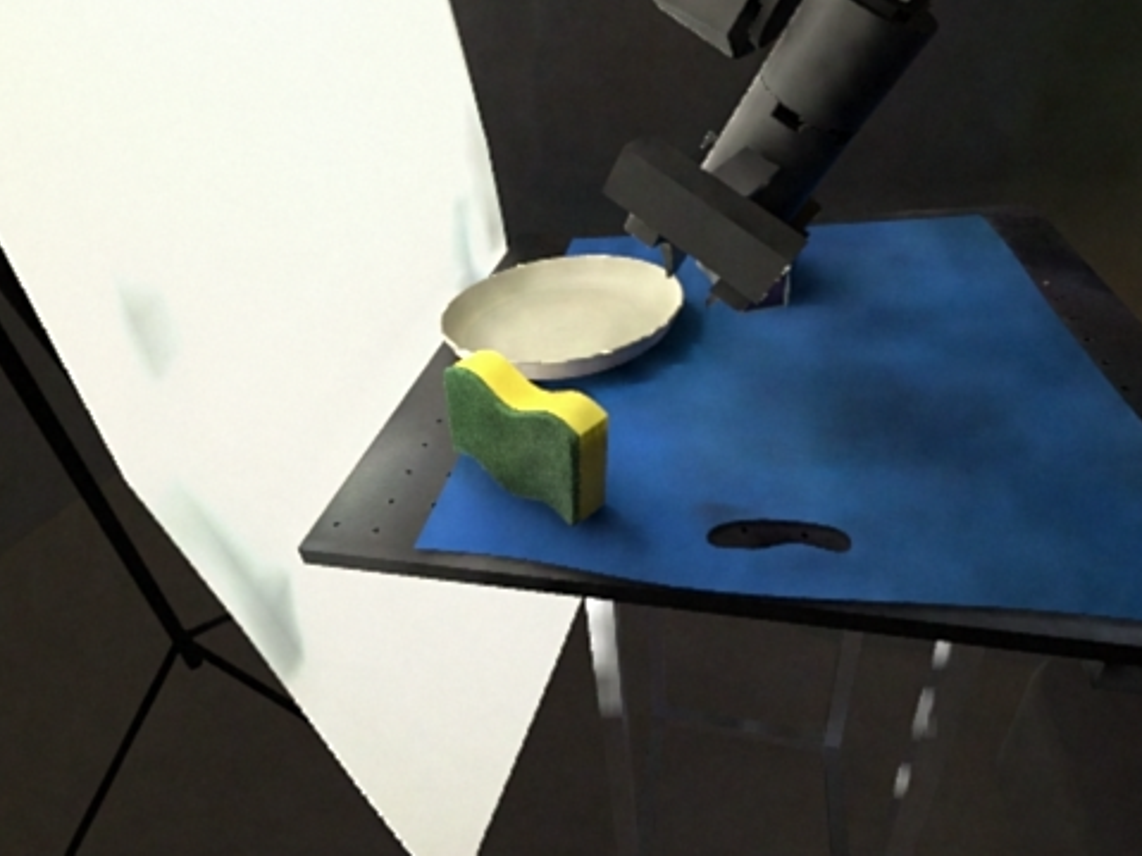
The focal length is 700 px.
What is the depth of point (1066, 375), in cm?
43.1
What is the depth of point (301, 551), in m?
0.424
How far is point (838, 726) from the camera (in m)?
0.932
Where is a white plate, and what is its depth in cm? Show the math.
Position in the image: (630, 311)
Endpoints: (443, 334), (681, 300)
Apparent span = sqrt((681 - 443)^2 + (334 - 300)^2) = 240 px
True span: about 19.7 cm
Depth = focal length * true span / apparent span = 700 * 19.7 / 240 = 57.5 cm
